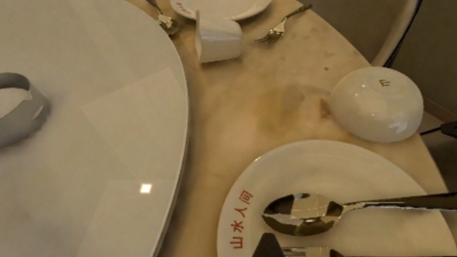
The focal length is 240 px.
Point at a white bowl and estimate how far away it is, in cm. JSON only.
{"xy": [393, 105], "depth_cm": 27.7}
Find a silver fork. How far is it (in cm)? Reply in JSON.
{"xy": [316, 256], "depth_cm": 21.0}
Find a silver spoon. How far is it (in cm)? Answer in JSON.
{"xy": [296, 220], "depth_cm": 23.0}
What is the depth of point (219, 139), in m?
0.30
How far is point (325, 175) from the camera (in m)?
0.26
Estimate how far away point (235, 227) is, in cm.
21.9
